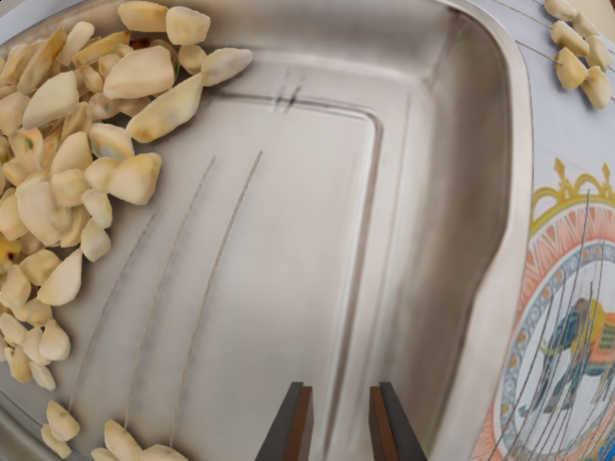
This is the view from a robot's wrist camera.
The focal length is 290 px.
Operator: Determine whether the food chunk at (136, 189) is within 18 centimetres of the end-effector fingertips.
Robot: yes
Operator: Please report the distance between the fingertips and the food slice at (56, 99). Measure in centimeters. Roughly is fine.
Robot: 21 centimetres
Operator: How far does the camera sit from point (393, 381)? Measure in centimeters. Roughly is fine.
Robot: 14 centimetres
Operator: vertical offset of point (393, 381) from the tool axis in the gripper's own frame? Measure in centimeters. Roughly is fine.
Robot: down by 2 centimetres
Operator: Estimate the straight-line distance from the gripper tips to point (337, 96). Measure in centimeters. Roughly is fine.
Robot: 14 centimetres
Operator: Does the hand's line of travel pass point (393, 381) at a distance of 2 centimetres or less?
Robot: no
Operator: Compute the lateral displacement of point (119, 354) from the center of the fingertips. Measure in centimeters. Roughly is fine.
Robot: left by 13 centimetres
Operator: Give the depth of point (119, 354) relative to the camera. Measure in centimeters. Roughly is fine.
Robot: 13 centimetres
